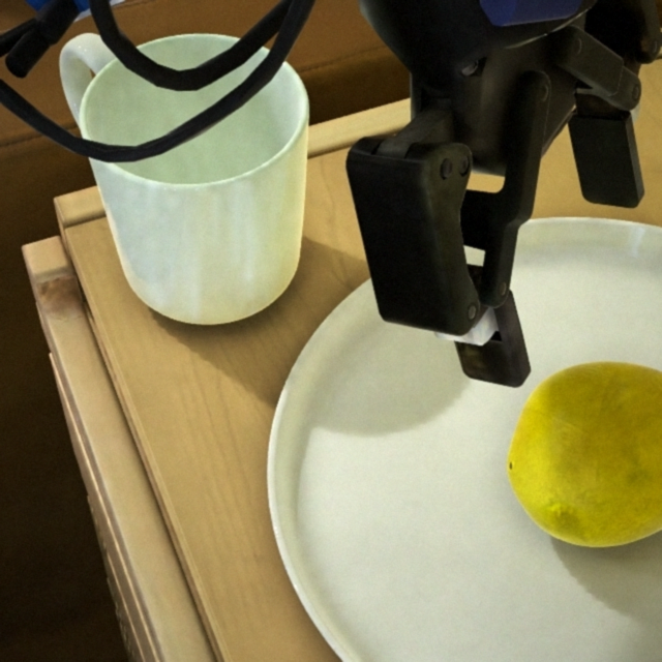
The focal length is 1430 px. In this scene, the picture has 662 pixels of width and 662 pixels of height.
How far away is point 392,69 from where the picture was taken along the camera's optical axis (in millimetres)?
812

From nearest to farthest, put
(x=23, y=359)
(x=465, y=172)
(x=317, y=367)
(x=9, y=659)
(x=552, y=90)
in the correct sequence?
(x=465, y=172) → (x=552, y=90) → (x=317, y=367) → (x=23, y=359) → (x=9, y=659)

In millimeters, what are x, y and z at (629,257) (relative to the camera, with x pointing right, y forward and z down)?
(134, 642, -33)

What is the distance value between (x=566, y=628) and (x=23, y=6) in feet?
2.738

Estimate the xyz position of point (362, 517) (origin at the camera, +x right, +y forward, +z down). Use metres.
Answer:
(0.012, 0.560, 0.073)

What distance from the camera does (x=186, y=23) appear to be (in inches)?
32.16

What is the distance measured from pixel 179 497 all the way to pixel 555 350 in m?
0.172

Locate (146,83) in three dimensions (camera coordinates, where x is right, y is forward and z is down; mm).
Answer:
(-79, 608, -105)

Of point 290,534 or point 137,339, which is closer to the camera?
point 290,534

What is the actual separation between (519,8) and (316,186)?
1.198 ft

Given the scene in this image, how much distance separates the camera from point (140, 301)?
25.17 inches

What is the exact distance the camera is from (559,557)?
549mm

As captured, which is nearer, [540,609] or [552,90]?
[552,90]

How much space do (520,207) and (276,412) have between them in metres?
0.192

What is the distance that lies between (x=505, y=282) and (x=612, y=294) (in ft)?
0.732

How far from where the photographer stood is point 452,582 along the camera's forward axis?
0.542 m

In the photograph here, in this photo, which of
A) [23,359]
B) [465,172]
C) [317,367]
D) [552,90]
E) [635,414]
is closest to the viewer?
[465,172]

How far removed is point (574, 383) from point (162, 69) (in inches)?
9.71

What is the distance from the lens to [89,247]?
2.165 feet

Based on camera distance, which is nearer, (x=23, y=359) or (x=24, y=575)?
(x=23, y=359)

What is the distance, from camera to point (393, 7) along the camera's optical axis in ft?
1.269

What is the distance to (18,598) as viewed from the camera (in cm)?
107.7

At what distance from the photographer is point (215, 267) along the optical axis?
58.4cm
